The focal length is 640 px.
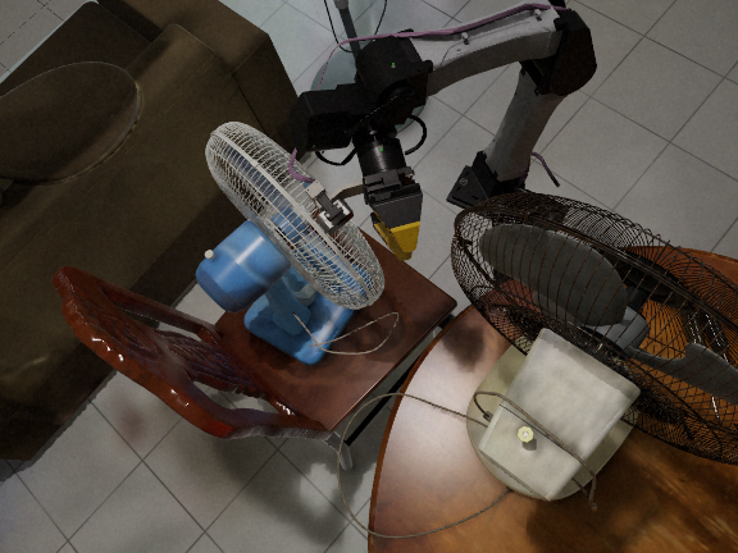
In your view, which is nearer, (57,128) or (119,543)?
(57,128)

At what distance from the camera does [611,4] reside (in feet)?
7.209

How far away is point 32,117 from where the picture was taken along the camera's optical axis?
1477mm

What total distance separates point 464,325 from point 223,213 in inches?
43.22

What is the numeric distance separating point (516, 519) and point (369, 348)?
1.864ft

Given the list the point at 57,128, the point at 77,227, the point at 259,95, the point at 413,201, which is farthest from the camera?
the point at 259,95

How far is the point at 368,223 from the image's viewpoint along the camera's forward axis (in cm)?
207.6

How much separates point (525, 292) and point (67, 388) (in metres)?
1.414

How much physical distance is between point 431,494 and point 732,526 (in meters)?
0.452

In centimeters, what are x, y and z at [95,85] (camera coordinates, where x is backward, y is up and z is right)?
(-148.7, 43.5, -62.1)

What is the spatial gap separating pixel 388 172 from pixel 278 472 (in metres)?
1.317

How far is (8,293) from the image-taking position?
59.38 inches

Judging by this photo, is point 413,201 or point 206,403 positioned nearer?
point 413,201

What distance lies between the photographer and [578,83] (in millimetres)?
841

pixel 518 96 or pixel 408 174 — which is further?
pixel 518 96

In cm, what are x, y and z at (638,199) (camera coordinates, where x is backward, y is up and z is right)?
(-192.8, 23.6, 82.0)

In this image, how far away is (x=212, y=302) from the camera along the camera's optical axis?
6.833 feet

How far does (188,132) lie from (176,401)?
0.923 metres

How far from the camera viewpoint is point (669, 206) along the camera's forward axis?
1901 millimetres

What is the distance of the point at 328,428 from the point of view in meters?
1.428

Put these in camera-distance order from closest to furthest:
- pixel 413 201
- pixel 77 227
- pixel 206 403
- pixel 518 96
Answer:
pixel 413 201, pixel 518 96, pixel 206 403, pixel 77 227

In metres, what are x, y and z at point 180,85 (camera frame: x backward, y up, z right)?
(-1.555, 0.458, -0.451)

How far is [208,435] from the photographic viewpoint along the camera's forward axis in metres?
1.926
